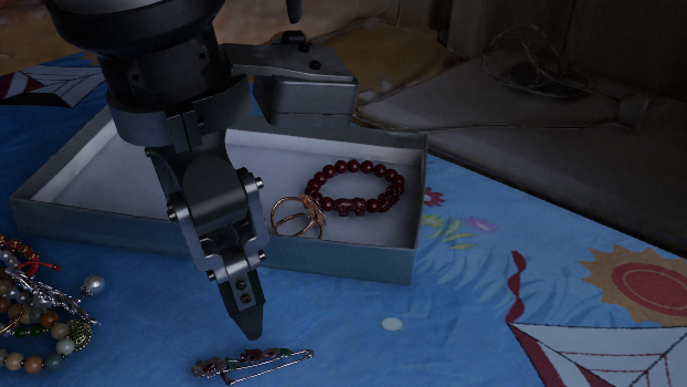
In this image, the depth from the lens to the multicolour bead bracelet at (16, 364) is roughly 40 cm.
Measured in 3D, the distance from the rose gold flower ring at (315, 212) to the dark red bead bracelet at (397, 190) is 9 cm.
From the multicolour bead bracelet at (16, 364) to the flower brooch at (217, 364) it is 12 cm.
